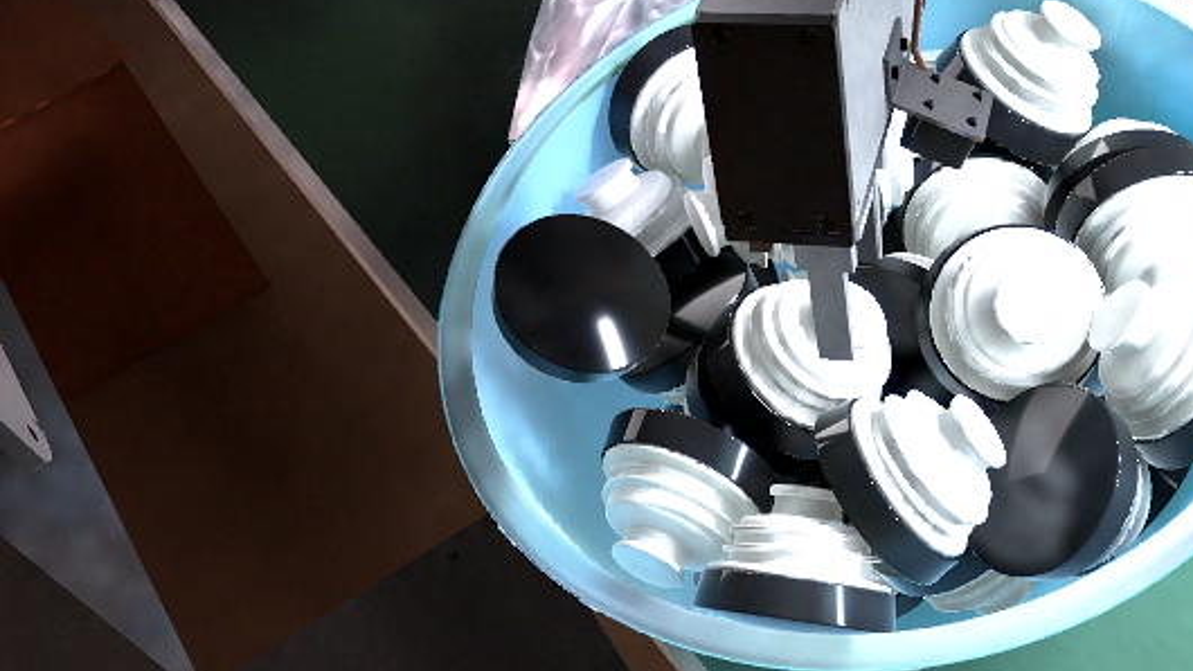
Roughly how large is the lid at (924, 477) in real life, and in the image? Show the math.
True size ≈ 6.8 cm
Opposite edges: (847, 400), (973, 526)
Size in pixels = √((973 − 847)² + (526 − 400)²) = 178 px
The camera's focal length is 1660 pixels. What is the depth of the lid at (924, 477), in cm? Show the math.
Distance = focal length × true size / size in pixels = 1660 × 6.8 / 178 = 63.4 cm
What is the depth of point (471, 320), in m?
0.71
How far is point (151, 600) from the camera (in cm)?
38.8
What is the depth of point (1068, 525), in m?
0.61
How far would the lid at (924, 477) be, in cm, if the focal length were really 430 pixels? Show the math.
Distance = focal length × true size / size in pixels = 430 × 6.8 / 178 = 16.4 cm
